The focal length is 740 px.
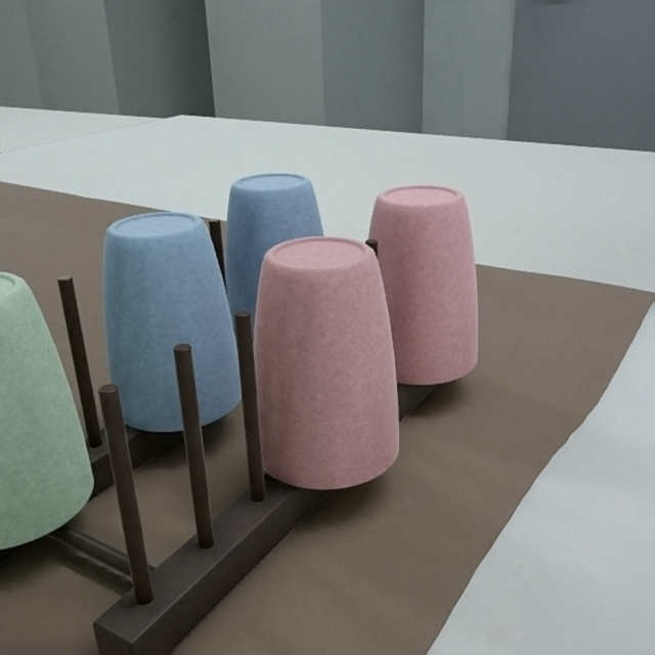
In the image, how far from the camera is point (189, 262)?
1.286 ft

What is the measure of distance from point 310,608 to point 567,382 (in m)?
0.261

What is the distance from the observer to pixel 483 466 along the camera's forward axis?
415mm

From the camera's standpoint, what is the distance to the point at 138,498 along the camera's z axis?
39.8 cm

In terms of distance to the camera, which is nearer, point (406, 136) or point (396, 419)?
point (396, 419)

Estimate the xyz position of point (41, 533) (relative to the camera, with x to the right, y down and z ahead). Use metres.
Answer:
(-0.130, 0.094, 0.336)

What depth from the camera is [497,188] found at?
986mm

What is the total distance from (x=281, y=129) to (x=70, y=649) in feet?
4.174

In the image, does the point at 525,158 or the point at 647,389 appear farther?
the point at 525,158

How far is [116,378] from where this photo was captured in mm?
415

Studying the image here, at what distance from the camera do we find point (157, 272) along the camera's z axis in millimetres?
385

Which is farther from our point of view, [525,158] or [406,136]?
[406,136]

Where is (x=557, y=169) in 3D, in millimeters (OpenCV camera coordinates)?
(337, -232, 1082)

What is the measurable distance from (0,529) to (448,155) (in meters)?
1.004

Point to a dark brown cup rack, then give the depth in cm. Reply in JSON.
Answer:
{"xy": [178, 603], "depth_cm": 29.9}

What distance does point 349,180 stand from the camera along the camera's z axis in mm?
1051

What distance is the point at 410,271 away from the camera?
432 millimetres

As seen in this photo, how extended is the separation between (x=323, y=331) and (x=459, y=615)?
137 mm
